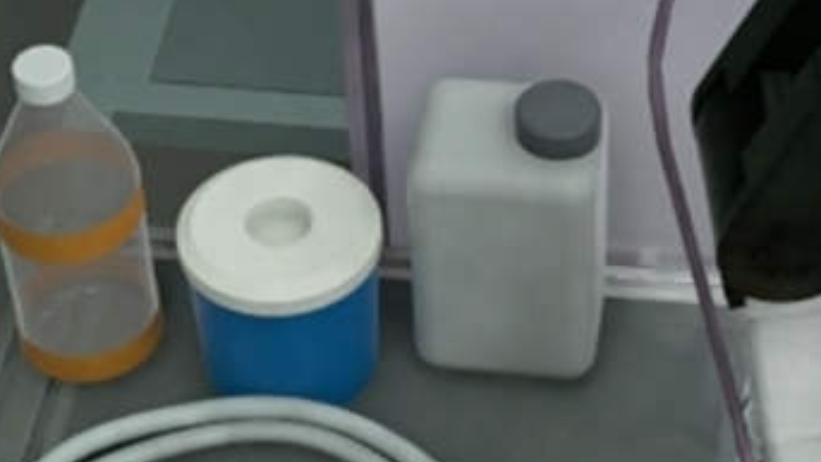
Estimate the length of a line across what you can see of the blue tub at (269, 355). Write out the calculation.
Physical span ≈ 9.9 cm
Opposite edges: (203, 351), (378, 331)
Span in the image = √((378 - 203)² + (351 - 331)²) = 176 px
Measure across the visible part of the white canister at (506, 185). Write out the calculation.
Physical span ≈ 17.2 cm
Opposite edges: (502, 372), (509, 83)
Span in the image = √((509 - 502)² + (372 - 83)²) = 289 px
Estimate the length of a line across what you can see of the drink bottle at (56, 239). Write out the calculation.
Physical span ≈ 8.0 cm
Opposite edges: (2, 249), (145, 224)
Span in the image = √((145 - 2)² + (249 - 224)²) = 145 px
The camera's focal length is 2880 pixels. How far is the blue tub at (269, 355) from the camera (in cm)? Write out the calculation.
Depth = focal length · physical span / span in the image = 2880 · 9.9 / 176 = 162.0 cm
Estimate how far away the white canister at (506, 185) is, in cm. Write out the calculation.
Depth = focal length · physical span / span in the image = 2880 · 17.2 / 289 = 171.4 cm
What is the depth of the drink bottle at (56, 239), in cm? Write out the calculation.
Depth = focal length · physical span / span in the image = 2880 · 8.0 / 145 = 158.9 cm
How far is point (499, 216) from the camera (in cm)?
155.8
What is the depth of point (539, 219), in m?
1.555
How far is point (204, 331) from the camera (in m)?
1.616
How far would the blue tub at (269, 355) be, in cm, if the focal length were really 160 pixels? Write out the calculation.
Depth = focal length · physical span / span in the image = 160 · 9.9 / 176 = 9.0 cm
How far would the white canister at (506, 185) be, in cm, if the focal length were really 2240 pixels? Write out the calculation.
Depth = focal length · physical span / span in the image = 2240 · 17.2 / 289 = 133.3 cm
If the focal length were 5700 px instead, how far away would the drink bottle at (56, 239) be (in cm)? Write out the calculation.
Depth = focal length · physical span / span in the image = 5700 · 8.0 / 145 = 314.5 cm
